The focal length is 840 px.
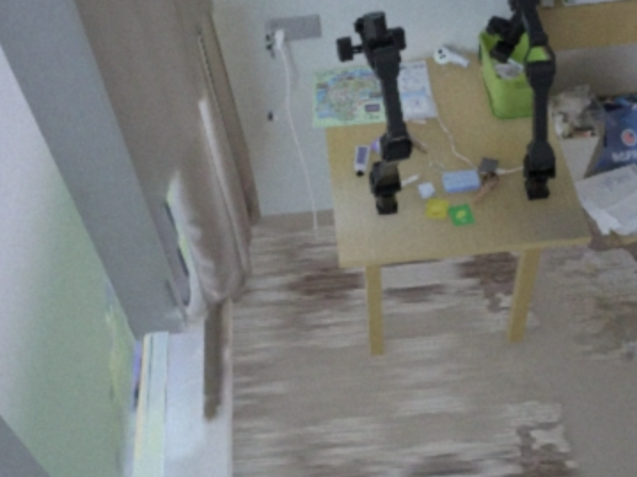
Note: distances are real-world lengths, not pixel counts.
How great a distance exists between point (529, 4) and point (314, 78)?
32.67 inches

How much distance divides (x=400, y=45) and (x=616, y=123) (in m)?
1.589

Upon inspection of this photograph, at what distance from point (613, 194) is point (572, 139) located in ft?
0.984

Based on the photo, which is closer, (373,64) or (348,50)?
(373,64)

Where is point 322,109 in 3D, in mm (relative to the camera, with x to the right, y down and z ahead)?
(13, -448, 2908)

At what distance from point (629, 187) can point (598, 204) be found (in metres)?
0.160

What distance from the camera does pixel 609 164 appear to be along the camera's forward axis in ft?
11.681

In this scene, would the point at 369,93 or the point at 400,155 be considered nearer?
the point at 400,155

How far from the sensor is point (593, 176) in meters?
3.547

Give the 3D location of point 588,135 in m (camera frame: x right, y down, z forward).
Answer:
(1.084, -0.413, 3.392)

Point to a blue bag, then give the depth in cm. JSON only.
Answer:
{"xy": [634, 132], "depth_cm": 350.8}

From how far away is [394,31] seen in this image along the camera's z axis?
2.272 meters

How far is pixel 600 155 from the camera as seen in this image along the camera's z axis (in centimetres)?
358.3

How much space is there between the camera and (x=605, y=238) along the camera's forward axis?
11.173 ft

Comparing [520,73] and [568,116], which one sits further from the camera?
[568,116]

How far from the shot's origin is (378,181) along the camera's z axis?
2.483 m

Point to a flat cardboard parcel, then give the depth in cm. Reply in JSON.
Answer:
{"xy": [623, 199], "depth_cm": 344.7}

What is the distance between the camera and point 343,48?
7.441ft

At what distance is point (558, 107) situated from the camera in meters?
3.428
